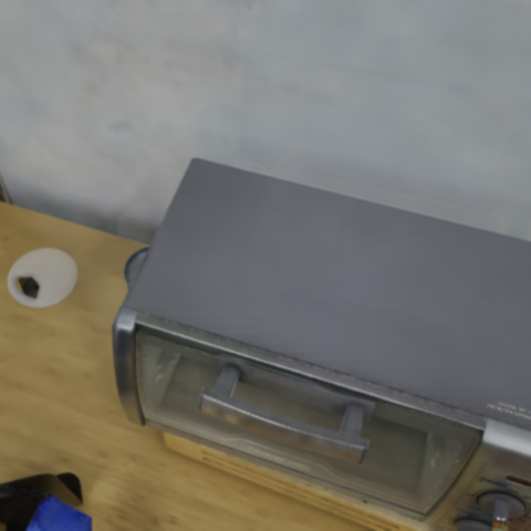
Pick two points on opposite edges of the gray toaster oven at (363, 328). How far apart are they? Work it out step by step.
True span ~ 27.3 cm
Edges: (322, 486), (395, 206)
Apparent span = sqrt((395 - 322)**2 + (486 - 206)**2) = 289 px
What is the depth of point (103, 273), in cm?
85.3
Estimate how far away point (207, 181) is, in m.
0.62
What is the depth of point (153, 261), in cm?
57.4
